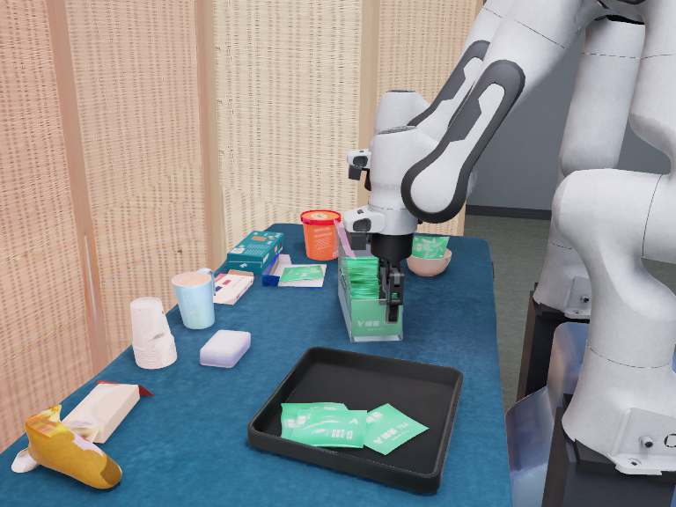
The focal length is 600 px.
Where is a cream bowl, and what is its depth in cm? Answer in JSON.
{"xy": [430, 267], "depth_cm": 148.1}
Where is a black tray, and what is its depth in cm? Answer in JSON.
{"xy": [320, 374], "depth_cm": 105.0}
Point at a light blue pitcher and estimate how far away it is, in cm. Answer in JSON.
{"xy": [202, 288], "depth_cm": 118.7}
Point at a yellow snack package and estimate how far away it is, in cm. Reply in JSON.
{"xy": [80, 452], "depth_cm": 76.7}
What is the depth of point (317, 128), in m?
1.997
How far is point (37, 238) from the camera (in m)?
1.634
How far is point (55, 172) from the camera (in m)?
1.667
